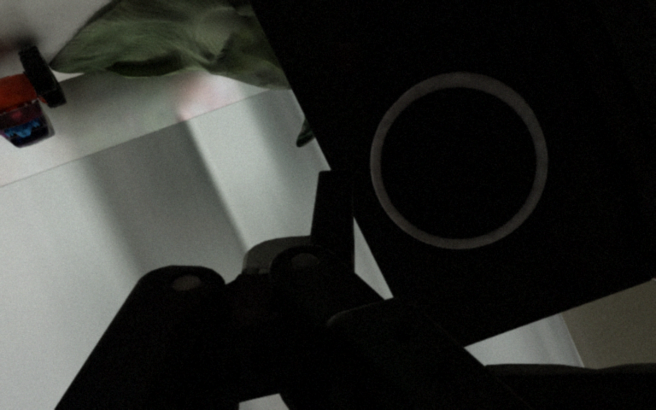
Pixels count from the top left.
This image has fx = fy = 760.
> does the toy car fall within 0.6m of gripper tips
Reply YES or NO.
YES
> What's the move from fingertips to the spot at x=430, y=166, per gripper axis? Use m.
0.013m left, 0.002m up and 0.013m forward from the fingertips.
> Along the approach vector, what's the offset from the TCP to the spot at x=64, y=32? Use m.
0.277m.
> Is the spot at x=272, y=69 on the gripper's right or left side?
Left, no doubt.
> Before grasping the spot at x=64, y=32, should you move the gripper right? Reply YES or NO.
NO
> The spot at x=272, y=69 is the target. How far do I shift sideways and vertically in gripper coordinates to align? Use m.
The alignment correction needed for the spot at x=272, y=69 in the gripper's own frame is 0.077m left and 0.055m down.
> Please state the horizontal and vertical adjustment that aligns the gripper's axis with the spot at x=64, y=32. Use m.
To line the gripper up with the spot at x=64, y=32 in its own frame, it should move 0.193m left and 0.027m down.
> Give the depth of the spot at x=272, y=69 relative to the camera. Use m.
I'd estimate 0.468m.
